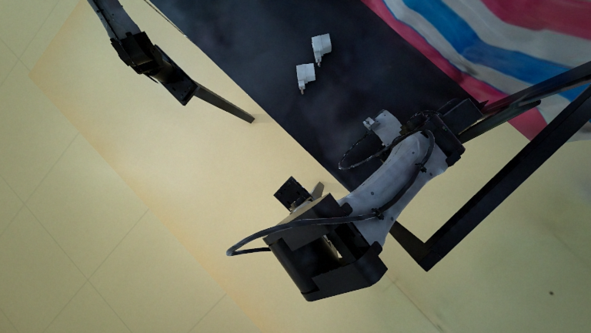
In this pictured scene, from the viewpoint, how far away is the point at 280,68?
2.198 feet

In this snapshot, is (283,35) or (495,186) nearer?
(495,186)

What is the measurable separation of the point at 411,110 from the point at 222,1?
65.5 centimetres

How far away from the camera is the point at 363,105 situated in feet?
2.081

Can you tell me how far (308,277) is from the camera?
253mm

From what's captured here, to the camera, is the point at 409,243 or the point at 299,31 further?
the point at 299,31

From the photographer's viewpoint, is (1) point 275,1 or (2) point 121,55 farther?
(1) point 275,1

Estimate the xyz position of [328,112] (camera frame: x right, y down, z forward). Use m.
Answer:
(0.094, -0.157, 0.650)

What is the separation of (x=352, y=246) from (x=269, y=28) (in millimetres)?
674

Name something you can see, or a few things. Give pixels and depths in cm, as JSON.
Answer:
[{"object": "white electrical fitting", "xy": [320, 47], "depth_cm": 60.9}]

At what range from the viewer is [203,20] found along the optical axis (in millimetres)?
706

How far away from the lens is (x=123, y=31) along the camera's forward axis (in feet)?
1.844

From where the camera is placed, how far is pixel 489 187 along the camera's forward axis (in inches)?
12.35

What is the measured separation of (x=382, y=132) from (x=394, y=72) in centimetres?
23.5

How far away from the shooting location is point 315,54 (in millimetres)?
618

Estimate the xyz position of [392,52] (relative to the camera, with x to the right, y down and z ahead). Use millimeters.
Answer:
(266, -315, 620)

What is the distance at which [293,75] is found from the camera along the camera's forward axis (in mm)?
664

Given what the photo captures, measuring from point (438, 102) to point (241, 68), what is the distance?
1.872ft
